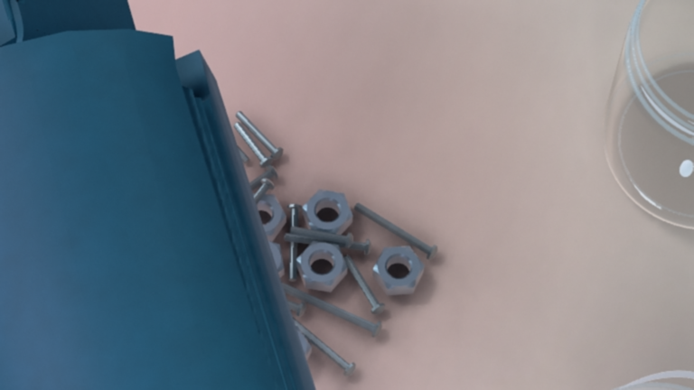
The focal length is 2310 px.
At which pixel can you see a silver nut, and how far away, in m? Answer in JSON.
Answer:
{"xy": [304, 264], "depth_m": 0.915}

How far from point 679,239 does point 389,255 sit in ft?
0.391

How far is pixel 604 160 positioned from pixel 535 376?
9.8cm

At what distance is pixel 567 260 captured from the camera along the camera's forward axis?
36.52 inches

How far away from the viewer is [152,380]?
0.383 metres

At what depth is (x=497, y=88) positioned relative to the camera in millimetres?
957

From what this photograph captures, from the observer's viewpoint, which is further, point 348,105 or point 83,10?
point 348,105

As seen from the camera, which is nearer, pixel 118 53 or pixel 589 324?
pixel 118 53

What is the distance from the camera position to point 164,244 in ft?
1.298

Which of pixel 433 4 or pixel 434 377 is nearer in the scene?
pixel 434 377

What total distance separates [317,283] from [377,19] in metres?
0.125

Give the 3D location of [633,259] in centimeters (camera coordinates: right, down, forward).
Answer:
(11.6, 2.6, 92.8)

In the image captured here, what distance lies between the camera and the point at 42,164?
39.8 cm

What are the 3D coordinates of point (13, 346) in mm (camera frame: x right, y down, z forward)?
(-56, 26, 388)

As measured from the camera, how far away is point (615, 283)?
0.924 meters

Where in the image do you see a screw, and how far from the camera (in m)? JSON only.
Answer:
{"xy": [368, 246], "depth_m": 0.922}

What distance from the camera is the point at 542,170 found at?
943 mm

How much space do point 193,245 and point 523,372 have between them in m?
0.523

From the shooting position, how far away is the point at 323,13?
3.181 feet
